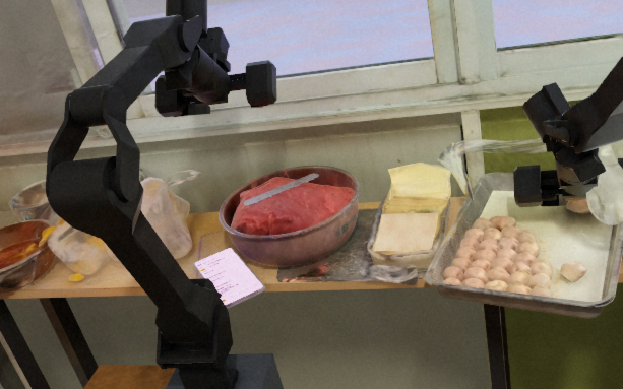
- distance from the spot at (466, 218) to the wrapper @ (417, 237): 10.5 centimeters
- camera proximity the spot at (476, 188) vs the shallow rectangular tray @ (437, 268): the shallow rectangular tray @ (437, 268)
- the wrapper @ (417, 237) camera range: 102.0 centimeters
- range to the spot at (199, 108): 102.8 centimeters
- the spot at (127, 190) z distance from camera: 63.0 centimeters
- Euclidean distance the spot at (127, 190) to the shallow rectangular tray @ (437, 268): 50.2 centimeters
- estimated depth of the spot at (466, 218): 106.8 centimeters
